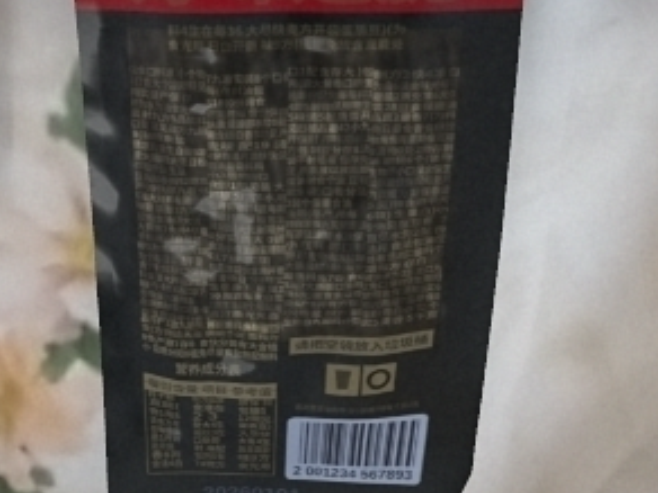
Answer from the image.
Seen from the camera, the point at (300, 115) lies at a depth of 19 cm.
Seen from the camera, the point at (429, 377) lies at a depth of 22 cm.
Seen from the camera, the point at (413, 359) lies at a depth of 21 cm.
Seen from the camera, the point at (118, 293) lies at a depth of 20 cm.
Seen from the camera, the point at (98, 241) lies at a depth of 20 cm.
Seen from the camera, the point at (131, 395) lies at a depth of 21 cm.
